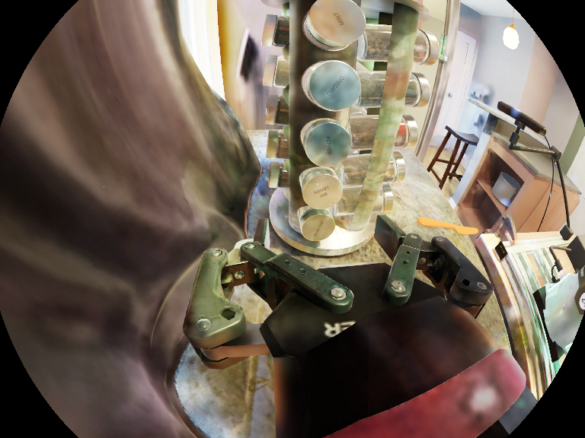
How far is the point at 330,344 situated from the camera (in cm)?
4.4

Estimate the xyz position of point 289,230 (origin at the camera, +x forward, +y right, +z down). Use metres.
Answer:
(0.321, -0.004, 0.018)

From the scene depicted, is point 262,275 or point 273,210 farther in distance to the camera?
point 273,210

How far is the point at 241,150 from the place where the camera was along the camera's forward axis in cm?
47.7

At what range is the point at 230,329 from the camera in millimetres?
65

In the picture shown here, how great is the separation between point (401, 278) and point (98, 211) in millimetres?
213

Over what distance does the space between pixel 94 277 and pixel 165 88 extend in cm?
21.9

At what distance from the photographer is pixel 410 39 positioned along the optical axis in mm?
126

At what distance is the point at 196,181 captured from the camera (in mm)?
293

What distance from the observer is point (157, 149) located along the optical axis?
223mm

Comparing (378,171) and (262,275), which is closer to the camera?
(262,275)

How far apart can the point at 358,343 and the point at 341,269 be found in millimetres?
60

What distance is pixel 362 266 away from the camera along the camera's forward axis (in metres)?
0.100

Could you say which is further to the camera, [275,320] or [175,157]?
[175,157]

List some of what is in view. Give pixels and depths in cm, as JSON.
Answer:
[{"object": "spice jar", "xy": [334, 148], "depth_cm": 18.5}, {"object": "orange knife", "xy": [459, 230], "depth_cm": 34.9}]

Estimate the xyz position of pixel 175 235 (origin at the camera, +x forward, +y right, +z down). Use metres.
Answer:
(0.225, -0.139, 0.020)

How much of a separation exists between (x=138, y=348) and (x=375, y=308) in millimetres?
268

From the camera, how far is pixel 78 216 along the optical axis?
10.6cm
